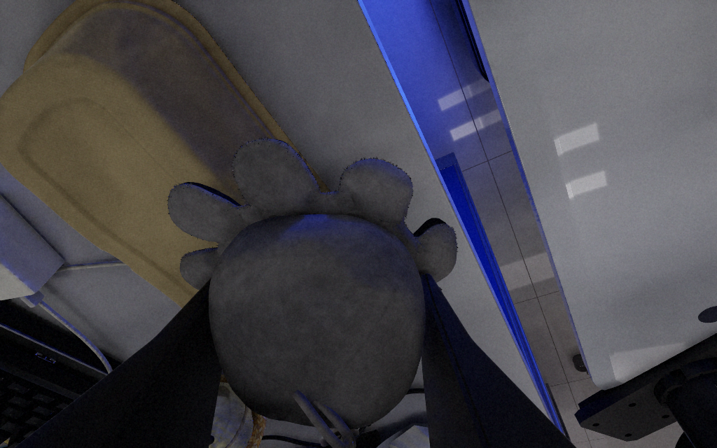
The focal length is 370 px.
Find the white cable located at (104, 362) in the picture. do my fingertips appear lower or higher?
In the picture, the fingertips appear higher than the white cable located at (104, 362).
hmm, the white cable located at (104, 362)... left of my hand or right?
I'd say left.
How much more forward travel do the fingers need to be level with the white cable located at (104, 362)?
12.5 cm or so.
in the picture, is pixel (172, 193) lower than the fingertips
No.
